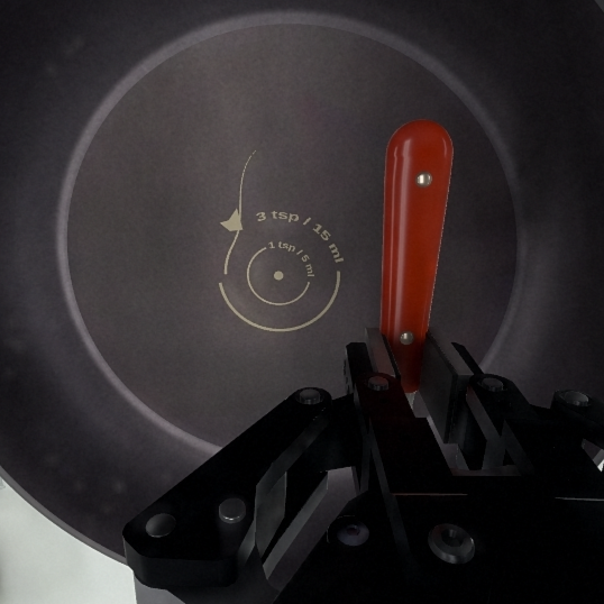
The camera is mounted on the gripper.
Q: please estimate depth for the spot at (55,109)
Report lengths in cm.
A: 21.4 centimeters
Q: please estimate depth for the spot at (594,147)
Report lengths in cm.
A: 20.0 centimeters
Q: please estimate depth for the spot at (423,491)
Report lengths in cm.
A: 8.1 centimeters
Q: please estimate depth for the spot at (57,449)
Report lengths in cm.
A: 24.8 centimeters
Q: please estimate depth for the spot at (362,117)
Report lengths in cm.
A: 22.1 centimeters
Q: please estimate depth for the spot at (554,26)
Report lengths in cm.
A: 17.9 centimeters
